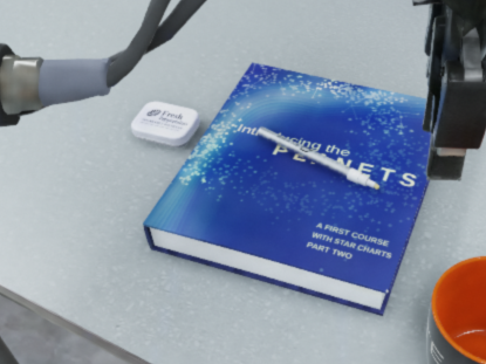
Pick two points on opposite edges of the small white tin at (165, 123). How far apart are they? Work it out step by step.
True size ≈ 6.2 cm
Edge pixels: (136, 116), (195, 131)
Apparent size = √((195 − 136)² + (131 − 116)²) = 61 px
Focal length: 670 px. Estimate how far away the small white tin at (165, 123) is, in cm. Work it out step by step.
Distance from the camera = focal length × true size / apparent size = 670 × 6.2 / 61 = 68.1 cm
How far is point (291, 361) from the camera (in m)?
0.511
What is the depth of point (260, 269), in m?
0.552
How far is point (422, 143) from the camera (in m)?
0.611
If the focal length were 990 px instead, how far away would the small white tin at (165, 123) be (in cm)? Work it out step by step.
Distance from the camera = focal length × true size / apparent size = 990 × 6.2 / 61 = 100.6 cm
